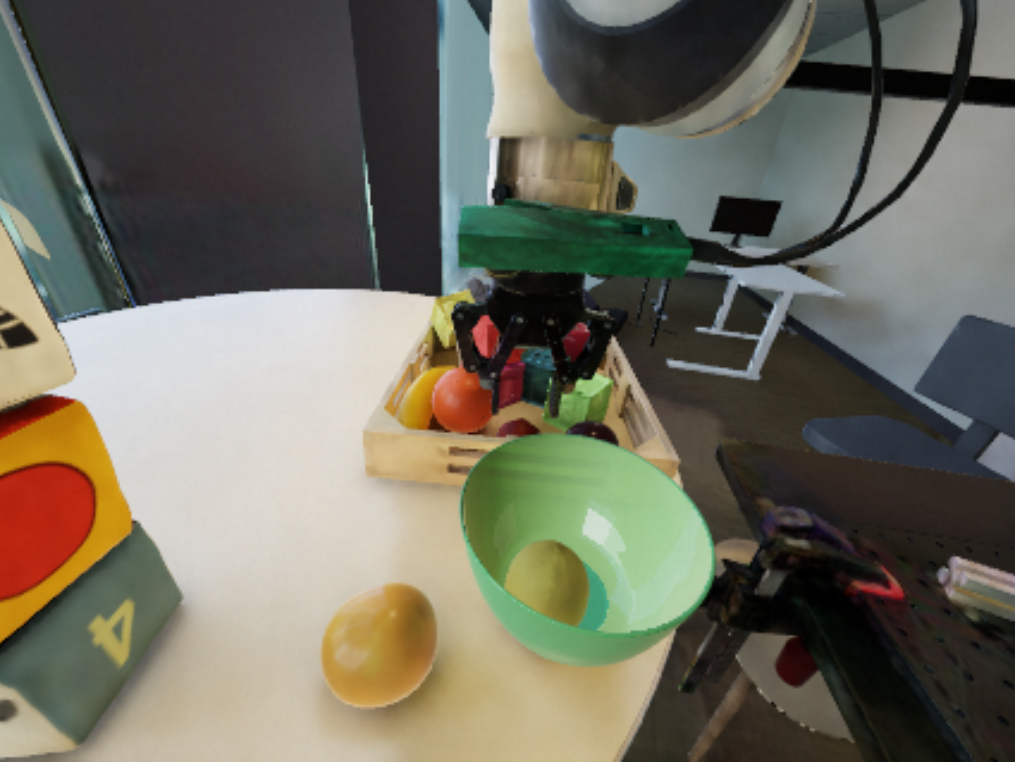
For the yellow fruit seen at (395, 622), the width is 0.059m.
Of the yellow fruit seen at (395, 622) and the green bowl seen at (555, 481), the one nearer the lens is the yellow fruit.
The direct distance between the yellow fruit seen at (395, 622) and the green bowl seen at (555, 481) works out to 0.158m.
